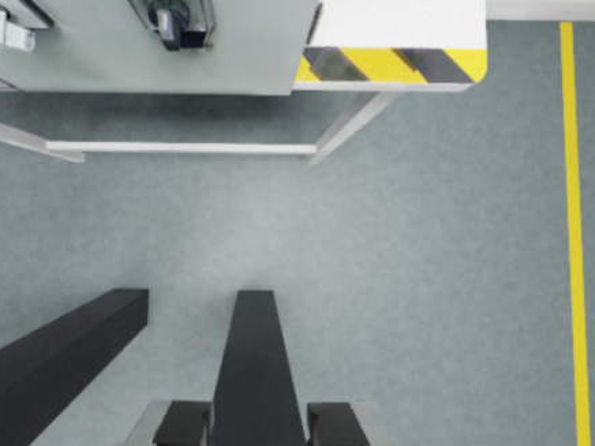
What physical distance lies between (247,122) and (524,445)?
1691 mm

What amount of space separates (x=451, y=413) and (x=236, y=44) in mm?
1587

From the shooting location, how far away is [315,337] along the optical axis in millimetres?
1308

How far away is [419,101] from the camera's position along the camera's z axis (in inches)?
52.43

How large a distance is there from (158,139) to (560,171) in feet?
5.454

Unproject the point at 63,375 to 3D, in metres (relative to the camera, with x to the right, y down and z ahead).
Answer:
(-0.535, 0.336, 0.658)

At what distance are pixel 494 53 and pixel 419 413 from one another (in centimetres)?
150.7

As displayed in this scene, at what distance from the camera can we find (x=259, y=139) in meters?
1.239

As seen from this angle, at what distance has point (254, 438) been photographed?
451mm

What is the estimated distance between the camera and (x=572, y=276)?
4.766 ft

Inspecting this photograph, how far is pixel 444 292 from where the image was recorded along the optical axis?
1378 millimetres

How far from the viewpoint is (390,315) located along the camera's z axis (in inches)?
53.12

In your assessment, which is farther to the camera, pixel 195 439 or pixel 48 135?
pixel 48 135

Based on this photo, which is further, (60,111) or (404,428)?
(404,428)

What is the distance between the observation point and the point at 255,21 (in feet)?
0.691

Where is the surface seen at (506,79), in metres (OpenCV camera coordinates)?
(0.850, -0.622, 1.383)

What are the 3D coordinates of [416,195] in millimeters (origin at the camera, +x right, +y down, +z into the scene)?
(463, -132, 1346)

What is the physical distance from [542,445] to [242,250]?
4.617 feet

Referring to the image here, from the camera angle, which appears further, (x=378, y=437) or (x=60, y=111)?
(x=60, y=111)

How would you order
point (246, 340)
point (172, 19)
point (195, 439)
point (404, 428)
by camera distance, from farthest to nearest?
1. point (404, 428)
2. point (246, 340)
3. point (172, 19)
4. point (195, 439)

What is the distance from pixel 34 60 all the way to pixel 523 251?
1653 millimetres

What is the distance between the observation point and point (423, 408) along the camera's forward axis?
4.538 ft

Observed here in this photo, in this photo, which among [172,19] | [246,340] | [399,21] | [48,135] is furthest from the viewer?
[48,135]
